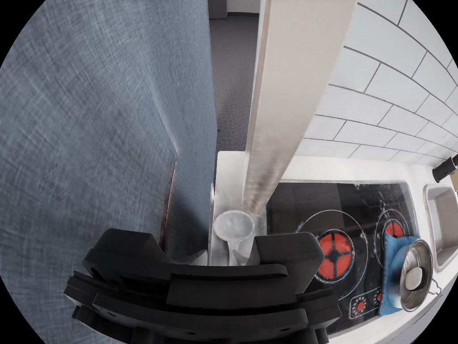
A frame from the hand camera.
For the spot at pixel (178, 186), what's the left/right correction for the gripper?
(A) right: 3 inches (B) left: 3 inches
B
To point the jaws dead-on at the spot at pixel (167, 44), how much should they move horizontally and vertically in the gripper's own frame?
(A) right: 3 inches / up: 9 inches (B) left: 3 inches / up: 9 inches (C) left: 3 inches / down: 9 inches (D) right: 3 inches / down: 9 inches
B
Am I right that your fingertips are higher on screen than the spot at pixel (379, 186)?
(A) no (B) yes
A
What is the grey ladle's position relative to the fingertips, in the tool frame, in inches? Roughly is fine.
right: 1 inch / up: 0 inches / forward: 1 inch
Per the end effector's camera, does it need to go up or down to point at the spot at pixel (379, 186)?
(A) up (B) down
A
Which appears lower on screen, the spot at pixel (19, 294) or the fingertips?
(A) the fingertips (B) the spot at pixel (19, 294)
B
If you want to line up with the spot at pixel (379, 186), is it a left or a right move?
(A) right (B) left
A
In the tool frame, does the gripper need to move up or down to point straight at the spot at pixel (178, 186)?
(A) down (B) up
A
